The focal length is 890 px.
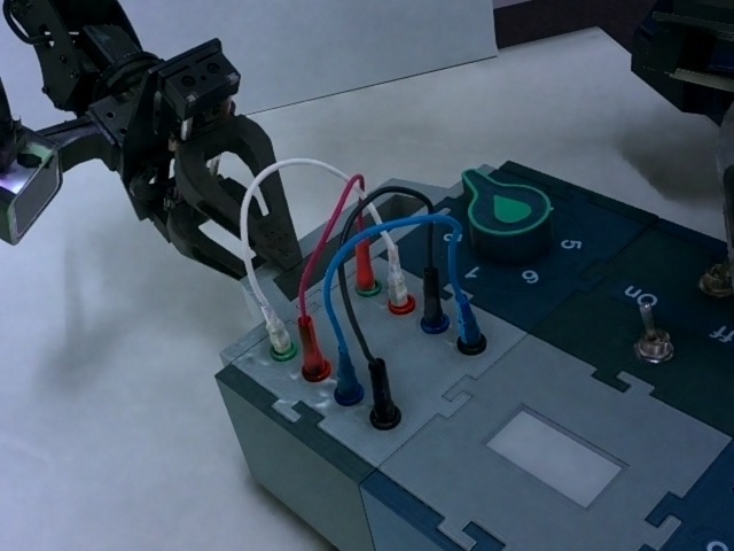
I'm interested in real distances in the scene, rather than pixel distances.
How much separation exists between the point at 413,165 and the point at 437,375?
326mm

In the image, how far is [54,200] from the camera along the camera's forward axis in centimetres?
73.3

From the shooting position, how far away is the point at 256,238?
0.465 metres

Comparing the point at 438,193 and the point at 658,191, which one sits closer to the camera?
the point at 438,193

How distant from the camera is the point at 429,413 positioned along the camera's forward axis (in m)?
0.381

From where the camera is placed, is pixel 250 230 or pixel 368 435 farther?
pixel 250 230

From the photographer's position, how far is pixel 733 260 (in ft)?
1.243

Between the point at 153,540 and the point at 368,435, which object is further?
the point at 153,540

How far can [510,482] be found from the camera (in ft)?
1.139

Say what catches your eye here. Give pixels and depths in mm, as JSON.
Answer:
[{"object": "blue wire plug", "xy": [467, 336], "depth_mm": 401}, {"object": "black wire plug", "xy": [383, 394], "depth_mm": 368}, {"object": "red wire plug", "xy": [310, 342], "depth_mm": 395}, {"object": "white wire plug", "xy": [396, 281], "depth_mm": 425}]

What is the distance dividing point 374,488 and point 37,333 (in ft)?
1.104

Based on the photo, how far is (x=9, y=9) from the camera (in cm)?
51.4

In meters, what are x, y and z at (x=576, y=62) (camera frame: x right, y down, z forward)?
(0.186, -0.189, 0.790)

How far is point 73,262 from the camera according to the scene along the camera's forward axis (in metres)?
0.660

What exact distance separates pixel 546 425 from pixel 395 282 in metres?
0.102

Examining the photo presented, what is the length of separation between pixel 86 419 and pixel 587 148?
0.411 metres

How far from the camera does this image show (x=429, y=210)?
1.263 ft

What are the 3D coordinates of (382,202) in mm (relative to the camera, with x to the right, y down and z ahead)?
(9, -42, 510)
